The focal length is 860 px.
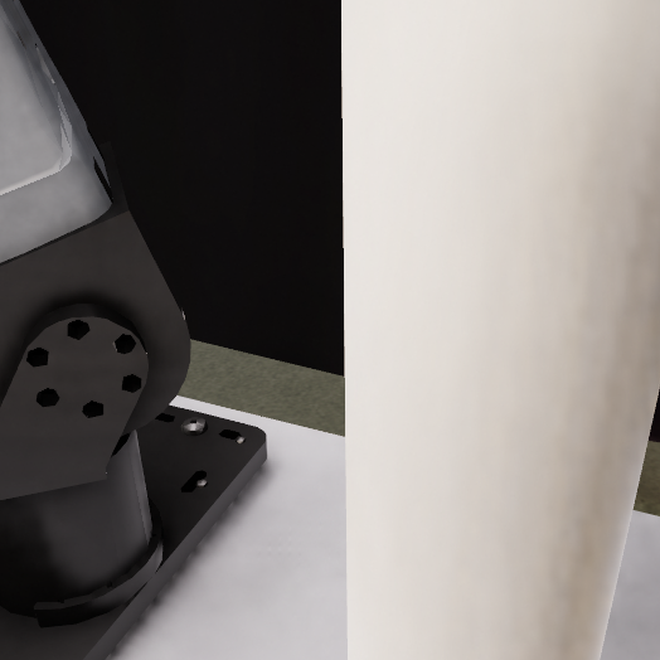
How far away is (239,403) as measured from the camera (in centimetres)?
156.7

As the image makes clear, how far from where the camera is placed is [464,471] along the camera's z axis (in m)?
0.052

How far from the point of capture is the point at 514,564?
55 millimetres

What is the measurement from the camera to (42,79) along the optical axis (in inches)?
9.00

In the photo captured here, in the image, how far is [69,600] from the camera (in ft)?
0.971

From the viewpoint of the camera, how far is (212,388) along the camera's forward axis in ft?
5.290

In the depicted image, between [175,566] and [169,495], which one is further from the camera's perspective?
[169,495]

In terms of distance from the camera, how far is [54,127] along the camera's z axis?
229 millimetres

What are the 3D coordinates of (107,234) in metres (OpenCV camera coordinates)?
(-0.061, -0.026, 0.238)

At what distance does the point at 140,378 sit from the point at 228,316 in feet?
3.025

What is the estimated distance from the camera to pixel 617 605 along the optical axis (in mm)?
319

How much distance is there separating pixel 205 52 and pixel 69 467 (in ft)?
2.712

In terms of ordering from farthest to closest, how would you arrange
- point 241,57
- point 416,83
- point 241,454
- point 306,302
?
point 306,302
point 241,57
point 241,454
point 416,83

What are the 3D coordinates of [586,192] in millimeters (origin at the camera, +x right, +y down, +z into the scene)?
(13, -7, 42)

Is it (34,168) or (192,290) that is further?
(192,290)

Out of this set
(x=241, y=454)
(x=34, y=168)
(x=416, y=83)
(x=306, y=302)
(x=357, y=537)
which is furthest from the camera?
(x=306, y=302)

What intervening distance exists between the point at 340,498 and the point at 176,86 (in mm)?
781

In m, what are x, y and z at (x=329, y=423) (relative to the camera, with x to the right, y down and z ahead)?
(-0.001, 0.165, 1.505)

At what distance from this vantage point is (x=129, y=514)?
11.85 inches

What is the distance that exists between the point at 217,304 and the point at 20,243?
3.086 feet

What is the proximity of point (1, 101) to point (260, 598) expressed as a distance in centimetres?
19.9

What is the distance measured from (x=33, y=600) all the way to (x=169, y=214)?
881 mm

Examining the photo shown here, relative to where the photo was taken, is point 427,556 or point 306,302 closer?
point 427,556
